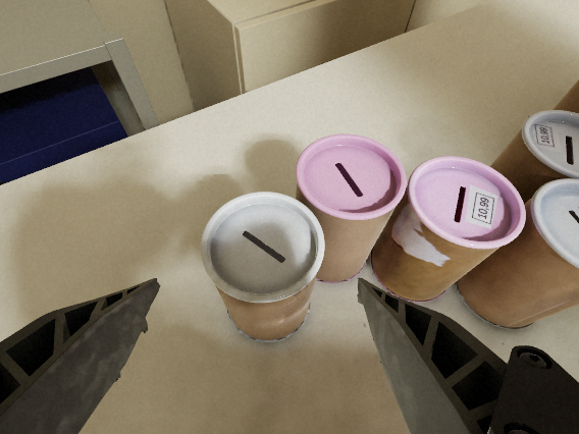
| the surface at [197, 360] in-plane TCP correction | 57 mm left / 109 mm down |
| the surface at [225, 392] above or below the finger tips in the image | below |
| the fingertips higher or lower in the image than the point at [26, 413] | higher |
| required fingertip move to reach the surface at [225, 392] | 32 mm left / 124 mm down / 67 mm forward |
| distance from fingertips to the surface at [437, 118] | 373 mm |
